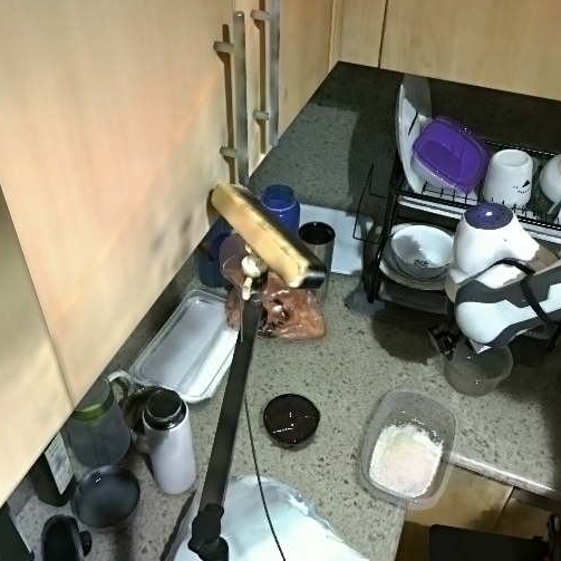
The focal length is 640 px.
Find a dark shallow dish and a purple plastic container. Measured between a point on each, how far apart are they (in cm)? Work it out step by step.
Dark shallow dish: pixel (105, 512), depth ≈ 110.2 cm
Purple plastic container: pixel (461, 152), depth ≈ 132.4 cm
Gap in the image plane ≈ 94.2 cm
Depth gap = 132.4 - 110.2 = 22.2 cm
Distance = sqrt(gap in the image plane^2 + depth gap^2) = sqrt(94.2^2 + 22.2^2) = 96.8 cm
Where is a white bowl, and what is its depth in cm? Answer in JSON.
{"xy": [415, 259], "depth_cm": 148.8}
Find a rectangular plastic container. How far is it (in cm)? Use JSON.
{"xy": [175, 356], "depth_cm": 135.1}
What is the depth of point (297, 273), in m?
0.610
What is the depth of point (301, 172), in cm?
168.8
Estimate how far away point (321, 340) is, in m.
1.400
